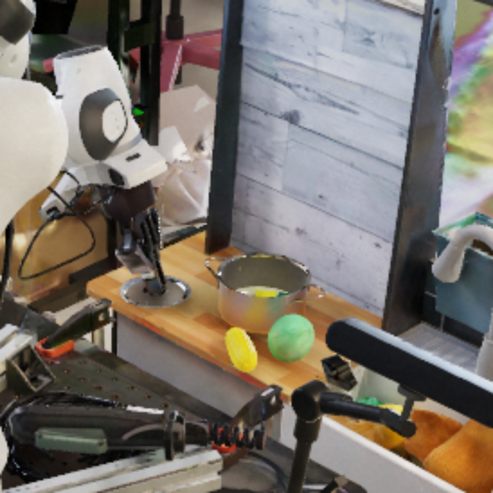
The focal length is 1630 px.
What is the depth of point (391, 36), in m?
2.113
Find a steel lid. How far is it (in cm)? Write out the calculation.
Location: (179, 288)
Edge pixels: (120, 291), (190, 291)
Size in pixels = 190 - 120 = 70 px
True size ≈ 9.8 cm
Depth = focal length × true size / size in pixels = 1630 × 9.8 / 70 = 228.2 cm
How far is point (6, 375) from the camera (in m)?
1.804
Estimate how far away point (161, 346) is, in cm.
227.5
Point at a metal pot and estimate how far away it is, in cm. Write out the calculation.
Location: (250, 319)
Edge pixels: (219, 297), (316, 285)
Size in pixels = √((316 - 219)² + (297 - 285)²) = 98 px
True size ≈ 13.5 cm
Depth = focal length × true size / size in pixels = 1630 × 13.5 / 98 = 224.5 cm
